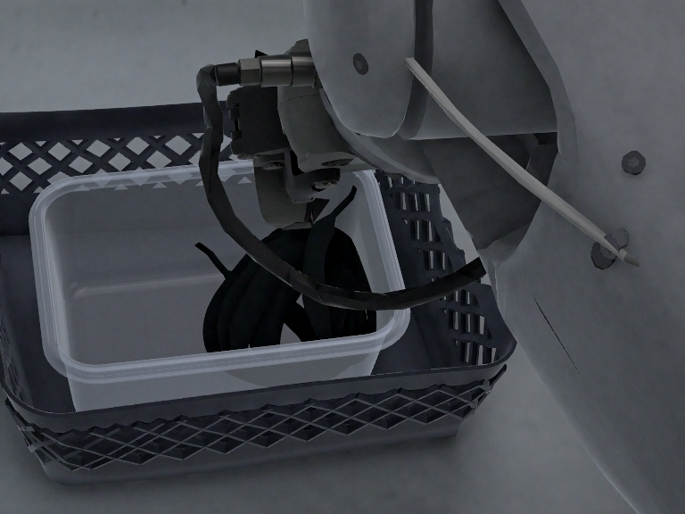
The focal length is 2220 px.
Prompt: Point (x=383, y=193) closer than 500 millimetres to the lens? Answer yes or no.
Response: No.

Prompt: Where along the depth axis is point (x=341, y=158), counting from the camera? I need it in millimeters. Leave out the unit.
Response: 718

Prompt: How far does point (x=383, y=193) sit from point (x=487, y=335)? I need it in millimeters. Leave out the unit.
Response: 104

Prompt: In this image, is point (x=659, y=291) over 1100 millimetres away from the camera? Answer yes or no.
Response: No.

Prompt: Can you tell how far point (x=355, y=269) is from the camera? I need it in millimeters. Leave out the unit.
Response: 900

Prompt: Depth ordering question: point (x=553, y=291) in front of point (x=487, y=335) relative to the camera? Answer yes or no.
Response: Yes.

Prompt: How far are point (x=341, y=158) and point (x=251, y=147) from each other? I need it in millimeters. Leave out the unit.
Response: 36

